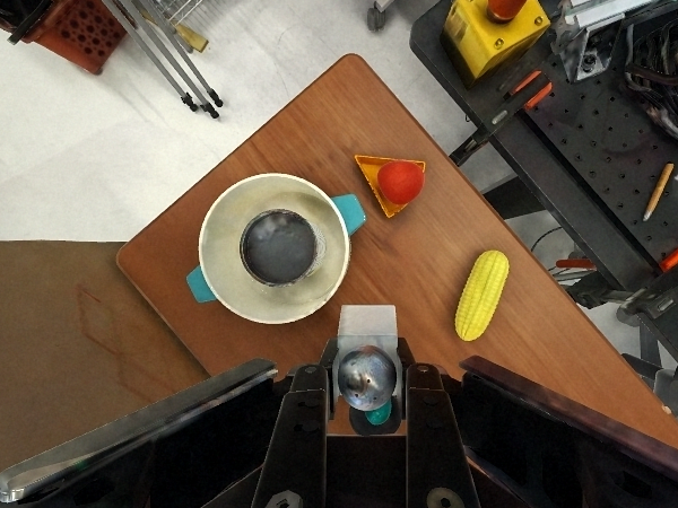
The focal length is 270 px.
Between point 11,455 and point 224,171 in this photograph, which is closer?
point 11,455

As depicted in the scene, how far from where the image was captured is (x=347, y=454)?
6.3cm

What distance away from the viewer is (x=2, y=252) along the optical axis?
248 mm

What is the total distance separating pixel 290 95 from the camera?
1.053 metres

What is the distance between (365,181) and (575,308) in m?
0.258

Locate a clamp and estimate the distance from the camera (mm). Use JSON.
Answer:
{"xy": [651, 297], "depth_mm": 245}

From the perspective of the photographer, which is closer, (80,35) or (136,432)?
(136,432)

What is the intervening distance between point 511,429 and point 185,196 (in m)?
0.332

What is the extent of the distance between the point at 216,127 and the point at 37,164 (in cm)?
71.8

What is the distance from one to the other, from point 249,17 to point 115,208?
90.9 centimetres

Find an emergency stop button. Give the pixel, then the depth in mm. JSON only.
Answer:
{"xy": [487, 10], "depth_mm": 246}

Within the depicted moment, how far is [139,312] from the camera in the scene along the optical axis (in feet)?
1.004

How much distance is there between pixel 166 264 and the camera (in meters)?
0.311

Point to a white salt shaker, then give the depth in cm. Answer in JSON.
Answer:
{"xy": [362, 349], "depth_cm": 11.5}

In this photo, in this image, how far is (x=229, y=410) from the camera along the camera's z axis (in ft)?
0.283

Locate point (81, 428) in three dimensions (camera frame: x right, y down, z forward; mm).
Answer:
(-167, 116, 206)

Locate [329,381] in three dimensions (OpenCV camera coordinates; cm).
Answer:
(-0.2, 5.0, 10.8)

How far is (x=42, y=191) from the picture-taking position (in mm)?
1201

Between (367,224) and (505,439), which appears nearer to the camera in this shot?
(505,439)

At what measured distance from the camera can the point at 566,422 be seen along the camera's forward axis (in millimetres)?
59
